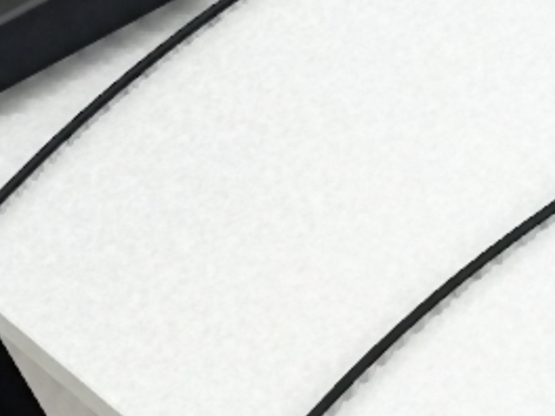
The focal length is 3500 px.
Need depth of pixel (91, 55) from the camera. (in m) Around 1.27 m
Is pixel (530, 181) nearer than 3 m to the camera or not? (Y/N) Y
How far are pixel (91, 120) and pixel (125, 265) from each other (m)? Around 0.07 m
How much is the distance from pixel (509, 299) to pixel (530, 181) (m)? Around 0.05 m
How far from pixel (74, 305) is pixel (526, 267) (m)? Around 0.16 m
How far into the scene is pixel (125, 265), counting from the camera (m)? Around 1.21 m
